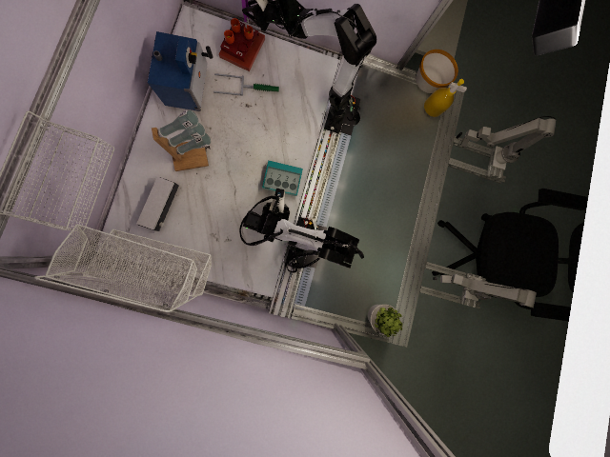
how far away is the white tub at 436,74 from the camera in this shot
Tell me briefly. Somewhere near 127.2 centimetres.
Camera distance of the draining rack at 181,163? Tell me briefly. Maybe 111.1 centimetres.
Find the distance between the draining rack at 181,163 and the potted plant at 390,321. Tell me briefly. Close to 101.7 centimetres.
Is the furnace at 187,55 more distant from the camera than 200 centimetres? no
